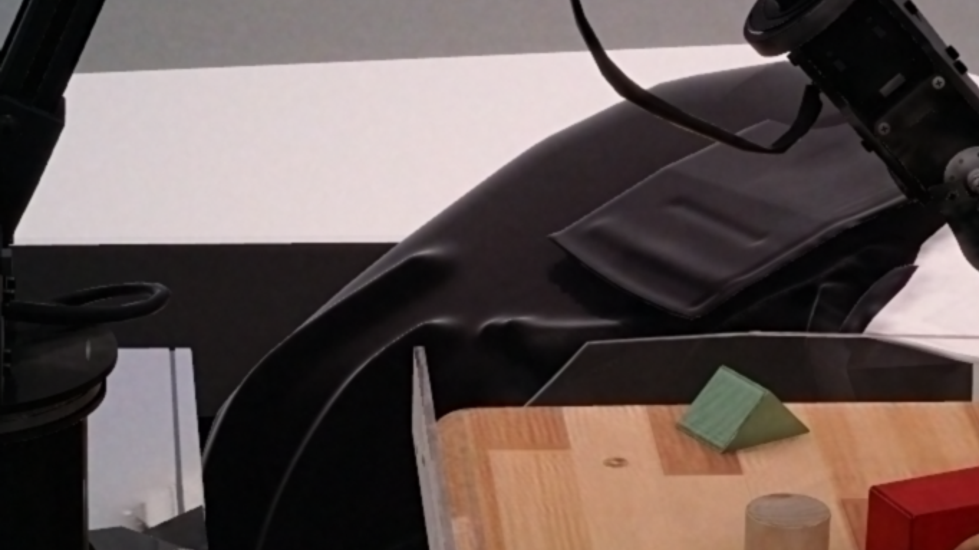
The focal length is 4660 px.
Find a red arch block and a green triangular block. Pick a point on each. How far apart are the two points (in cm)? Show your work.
Red arch block: at (906, 526), depth ≈ 155.9 cm
Green triangular block: at (761, 418), depth ≈ 167.8 cm
Offset across the image ≈ 5.8 cm
Depth offset = 167.8 − 155.9 = 11.9 cm
Total distance = √(offset across the image² + depth offset²) = √(5.8² + 11.9²) = 13.2 cm
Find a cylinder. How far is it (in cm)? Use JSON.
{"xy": [775, 537], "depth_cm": 154.4}
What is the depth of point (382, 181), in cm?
206.5
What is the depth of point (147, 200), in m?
2.031
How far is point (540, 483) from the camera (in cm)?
164.3
